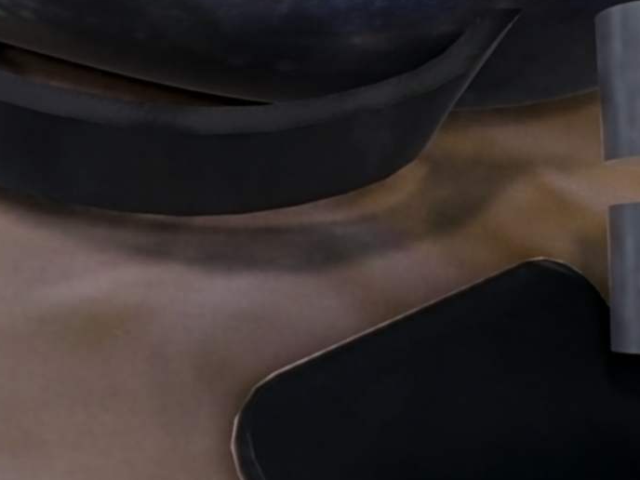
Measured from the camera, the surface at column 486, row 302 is 14.4 centimeters away.
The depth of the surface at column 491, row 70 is 16.4 centimeters.
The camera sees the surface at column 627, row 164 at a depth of 13.3 centimeters.
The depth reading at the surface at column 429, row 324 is 13.9 centimeters.
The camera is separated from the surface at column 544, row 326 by 14.4 centimeters.
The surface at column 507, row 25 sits 14.7 centimeters from the camera.
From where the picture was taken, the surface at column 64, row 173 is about 13.7 centimeters away.
